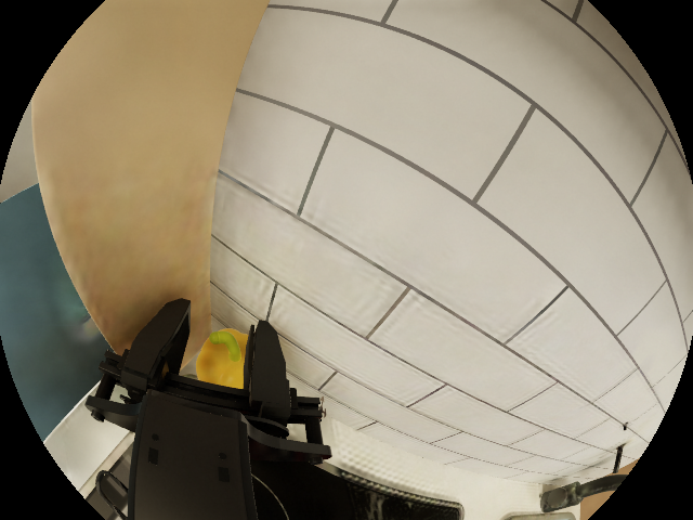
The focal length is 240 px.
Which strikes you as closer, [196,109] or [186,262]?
[196,109]

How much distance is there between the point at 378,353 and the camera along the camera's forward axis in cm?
11.1

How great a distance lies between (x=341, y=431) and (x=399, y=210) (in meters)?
0.180

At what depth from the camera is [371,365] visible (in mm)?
118

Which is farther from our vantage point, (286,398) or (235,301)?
(235,301)

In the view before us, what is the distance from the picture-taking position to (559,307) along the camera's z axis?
0.219 feet

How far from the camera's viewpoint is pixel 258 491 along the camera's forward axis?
10.3 centimetres

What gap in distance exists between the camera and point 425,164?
6.6 centimetres

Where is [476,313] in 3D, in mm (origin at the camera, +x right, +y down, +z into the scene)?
(49, 20, 82)

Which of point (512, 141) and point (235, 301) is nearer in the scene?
point (512, 141)

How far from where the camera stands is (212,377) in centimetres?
11.1

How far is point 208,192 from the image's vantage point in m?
0.096

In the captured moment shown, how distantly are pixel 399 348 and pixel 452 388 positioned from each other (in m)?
0.040

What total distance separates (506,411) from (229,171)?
191mm

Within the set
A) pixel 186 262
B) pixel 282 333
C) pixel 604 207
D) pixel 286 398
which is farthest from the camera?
pixel 282 333

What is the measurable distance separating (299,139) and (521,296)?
96 millimetres

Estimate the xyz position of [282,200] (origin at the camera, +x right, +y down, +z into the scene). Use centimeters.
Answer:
(-2.5, -2.3, 9.1)

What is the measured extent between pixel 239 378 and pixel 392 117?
0.141m

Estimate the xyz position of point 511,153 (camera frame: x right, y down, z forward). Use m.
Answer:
(0.047, -0.030, 0.054)

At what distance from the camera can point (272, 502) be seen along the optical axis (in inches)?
3.93

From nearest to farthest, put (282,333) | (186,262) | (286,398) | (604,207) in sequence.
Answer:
(604,207), (286,398), (186,262), (282,333)

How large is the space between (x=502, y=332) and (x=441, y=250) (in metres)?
0.045

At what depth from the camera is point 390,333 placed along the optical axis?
0.102m
